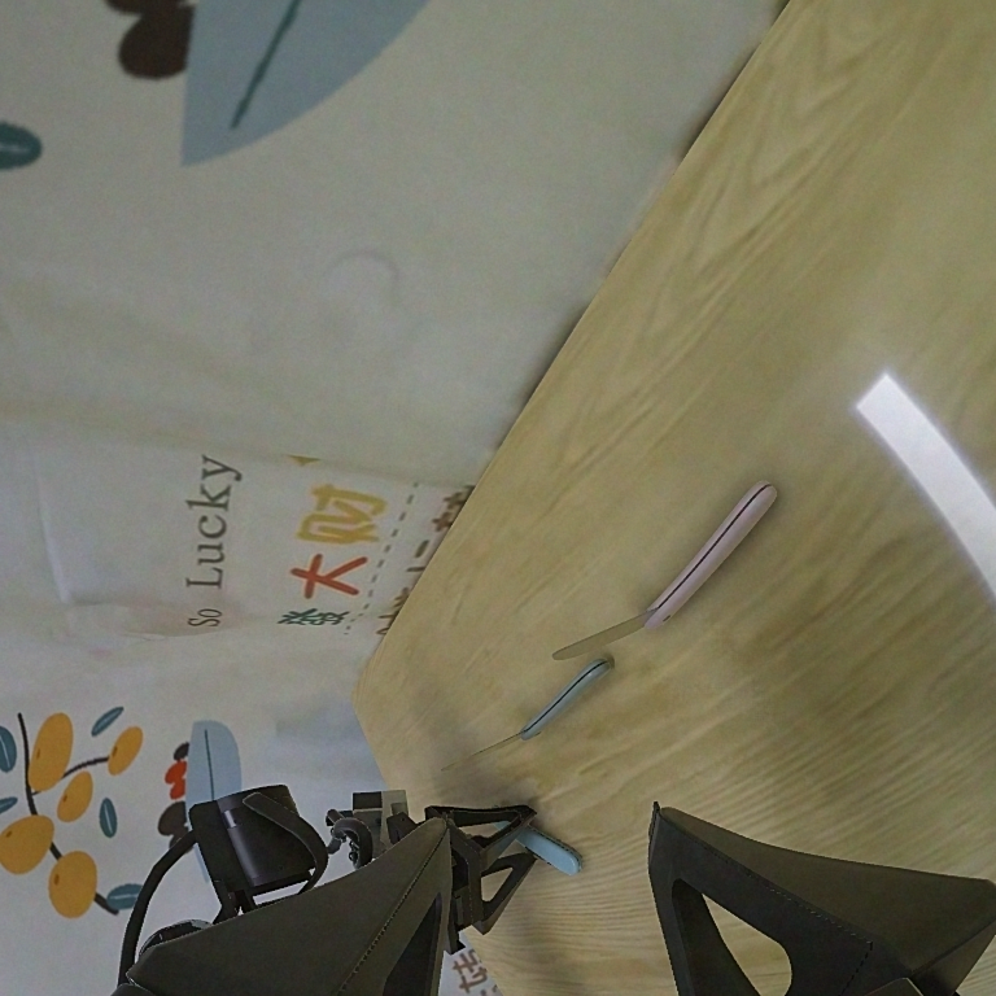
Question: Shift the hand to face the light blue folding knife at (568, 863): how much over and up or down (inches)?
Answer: right: 1.5; down: 6.9

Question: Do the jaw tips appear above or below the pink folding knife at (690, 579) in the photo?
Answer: below

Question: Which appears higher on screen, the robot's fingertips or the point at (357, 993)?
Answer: the robot's fingertips

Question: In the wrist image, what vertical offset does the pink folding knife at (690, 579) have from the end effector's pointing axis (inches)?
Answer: up: 1.6

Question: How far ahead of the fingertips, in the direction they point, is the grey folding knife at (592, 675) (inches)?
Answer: 6.3

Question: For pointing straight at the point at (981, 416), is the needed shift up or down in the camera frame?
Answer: up

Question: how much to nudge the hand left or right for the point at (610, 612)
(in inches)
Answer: right: 2.0

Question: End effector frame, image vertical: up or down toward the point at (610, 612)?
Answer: up

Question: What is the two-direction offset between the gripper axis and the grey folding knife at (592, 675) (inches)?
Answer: right: 1.5; down: 0.7

